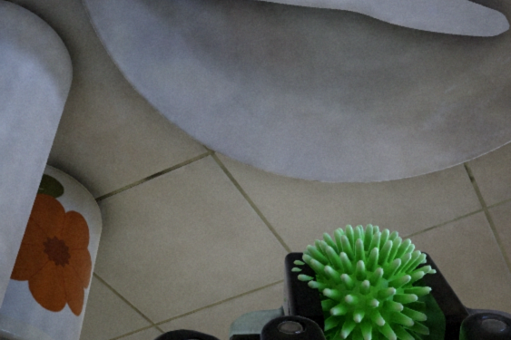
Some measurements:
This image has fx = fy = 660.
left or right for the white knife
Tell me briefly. Compared with the jaws, the white knife is off to the right.
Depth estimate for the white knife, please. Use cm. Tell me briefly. The camera is separated from the white knife by 25.9 centimeters.
